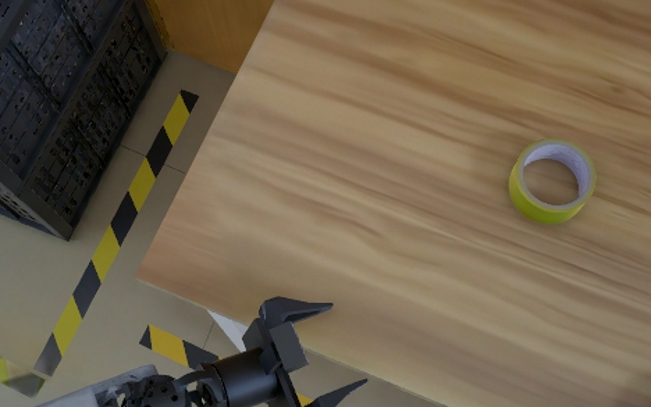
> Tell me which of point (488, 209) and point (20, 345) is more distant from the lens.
point (20, 345)
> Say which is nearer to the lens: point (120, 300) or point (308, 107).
point (308, 107)
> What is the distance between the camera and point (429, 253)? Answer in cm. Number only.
98.3
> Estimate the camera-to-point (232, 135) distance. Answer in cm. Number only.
104.0
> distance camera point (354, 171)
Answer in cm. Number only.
102.0
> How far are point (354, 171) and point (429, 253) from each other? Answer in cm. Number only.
13.8
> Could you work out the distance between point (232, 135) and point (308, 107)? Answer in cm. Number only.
10.1
